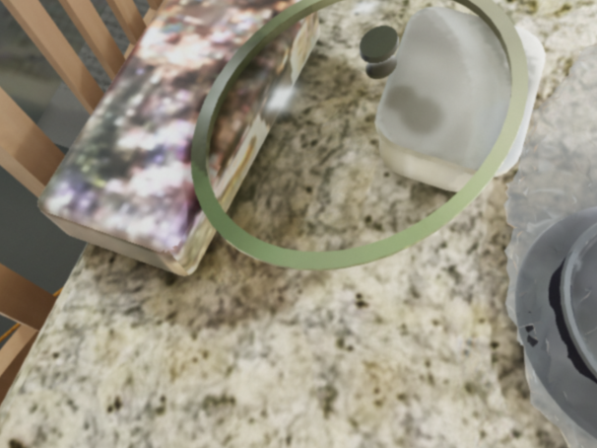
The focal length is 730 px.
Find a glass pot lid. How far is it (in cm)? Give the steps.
Position in the image: (351, 168)
Edge pixels: (205, 214), (515, 27)
Size in the image = sqrt((515 - 205)**2 + (214 - 27)**2) = 362 px
Physical size ~ 20.7 cm
Distance from the camera = focal length * physical size / size in the image = 730 * 20.7 / 362 = 41.7 cm
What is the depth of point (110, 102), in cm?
45.4
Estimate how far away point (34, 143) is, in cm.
59.5
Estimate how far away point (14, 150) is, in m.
0.573
